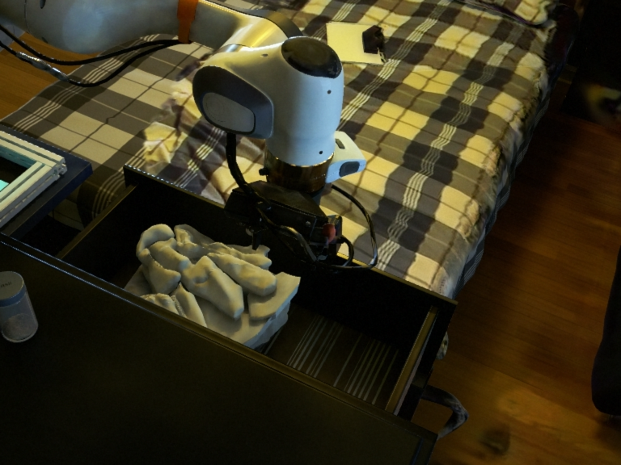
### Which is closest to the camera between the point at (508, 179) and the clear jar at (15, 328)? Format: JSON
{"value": "clear jar at (15, 328)"}

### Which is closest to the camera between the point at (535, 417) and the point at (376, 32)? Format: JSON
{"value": "point at (535, 417)"}

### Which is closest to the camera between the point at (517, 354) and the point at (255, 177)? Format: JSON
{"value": "point at (255, 177)"}

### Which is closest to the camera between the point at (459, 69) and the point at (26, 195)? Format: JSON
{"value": "point at (26, 195)"}

